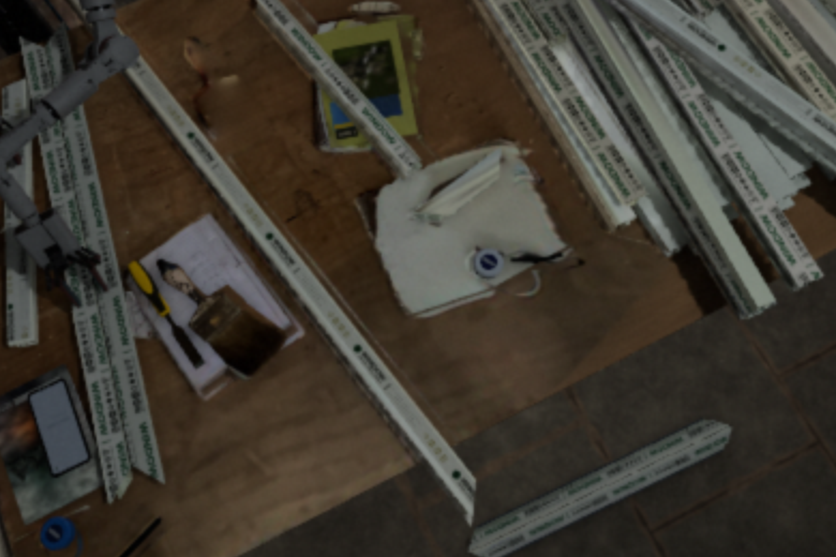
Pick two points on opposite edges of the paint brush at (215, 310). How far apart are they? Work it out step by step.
Physical size ≈ 30.3 cm
Edges: (167, 261), (267, 362)
Size in pixels = √((267 − 167)² + (362 − 261)²) = 142 px
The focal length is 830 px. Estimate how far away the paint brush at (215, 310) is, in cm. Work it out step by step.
Distance from the camera = focal length × physical size ÷ size in pixels = 830 × 30.3 ÷ 142 = 177.1 cm
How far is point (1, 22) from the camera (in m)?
2.267
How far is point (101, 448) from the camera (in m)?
1.607
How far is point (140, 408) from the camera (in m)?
1.628
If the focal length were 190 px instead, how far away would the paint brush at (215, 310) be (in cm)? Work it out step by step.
Distance from the camera = focal length × physical size ÷ size in pixels = 190 × 30.3 ÷ 142 = 40.5 cm
